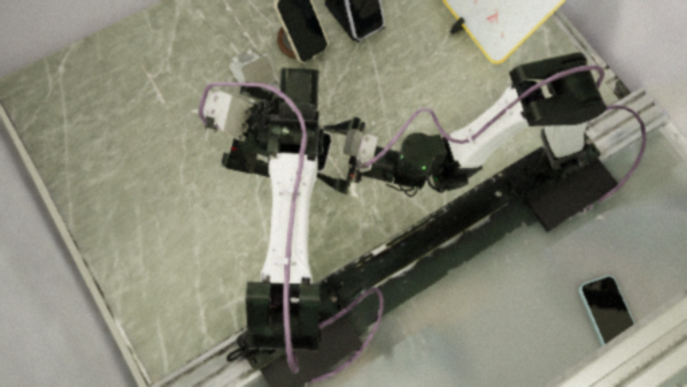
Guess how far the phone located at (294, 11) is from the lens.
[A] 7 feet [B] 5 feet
B
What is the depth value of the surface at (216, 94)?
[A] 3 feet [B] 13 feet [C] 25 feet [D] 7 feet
A
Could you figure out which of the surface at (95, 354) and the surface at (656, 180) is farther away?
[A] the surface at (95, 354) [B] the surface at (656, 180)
B
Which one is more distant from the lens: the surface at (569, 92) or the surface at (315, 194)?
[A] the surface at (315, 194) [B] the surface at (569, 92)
A
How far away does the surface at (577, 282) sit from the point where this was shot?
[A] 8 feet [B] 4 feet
B
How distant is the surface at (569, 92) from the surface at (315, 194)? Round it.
2 feet.
